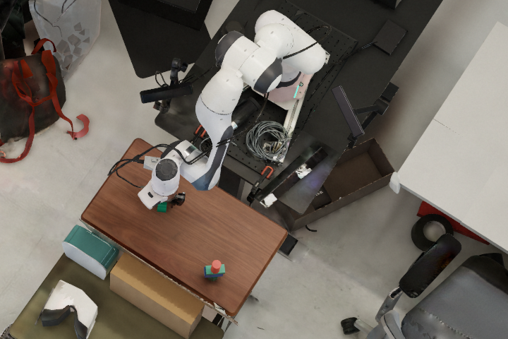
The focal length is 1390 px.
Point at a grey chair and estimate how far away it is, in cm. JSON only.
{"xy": [461, 316], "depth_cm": 469.6}
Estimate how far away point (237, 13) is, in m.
4.892
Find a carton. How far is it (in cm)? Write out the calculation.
Position in the image: (180, 311)
Endpoints: (112, 267), (198, 323)
Apparent span = √((198 - 112)² + (323 - 267)²) = 103 px
Physical span ≈ 33.0 cm
Distance from the camera = focal length · physical span / apparent span = 1390 · 33.0 / 103 = 445.3 cm
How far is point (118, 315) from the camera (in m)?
4.622
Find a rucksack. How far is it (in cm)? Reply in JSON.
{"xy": [32, 86], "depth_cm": 533.1}
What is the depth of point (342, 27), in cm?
488.2
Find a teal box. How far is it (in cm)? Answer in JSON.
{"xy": [89, 257], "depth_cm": 449.7}
